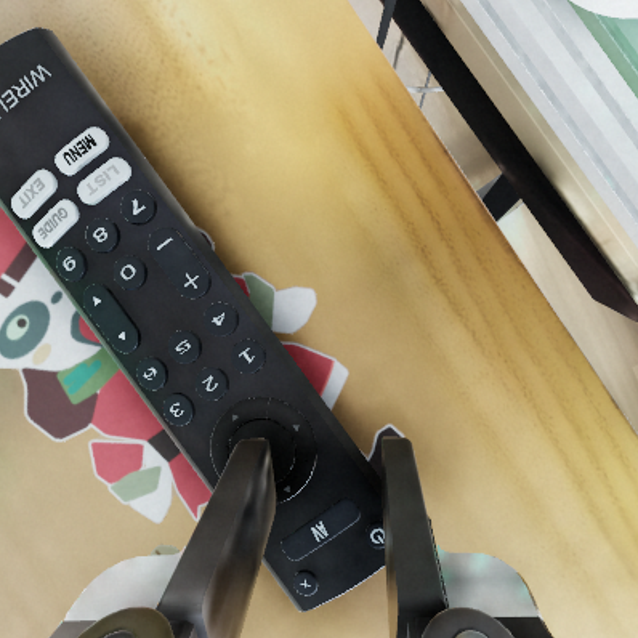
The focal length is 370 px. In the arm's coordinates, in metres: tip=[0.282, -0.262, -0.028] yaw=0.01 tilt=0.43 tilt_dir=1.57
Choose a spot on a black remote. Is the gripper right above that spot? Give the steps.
Black remote: at (161, 339)
Where the gripper would land: (328, 467)
Gap right in the picture ≈ -0.042 m
Gap up in the picture ≈ 0.031 m
Picture right, in the arm's axes = (cos(yaw), sin(yaw)) = (cos(0.01), sin(0.01)) = (1.000, 0.010)
Picture up, in the arm's axes = (-sin(yaw), cos(yaw)) = (-0.010, 1.000)
Move = gap right × picture right + gap up × picture up = -0.042 × (1.000, 0.010) + 0.031 × (-0.010, 1.000) = (-0.042, 0.031) m
Goal = tip + move = (0.282, -0.262) + (-0.042, 0.031) = (0.240, -0.231) m
Length of the move = √((-0.042)² + 0.031²) = 0.052 m
Lined up (within 0.02 m)? 0.052 ≥ 0.02, so no
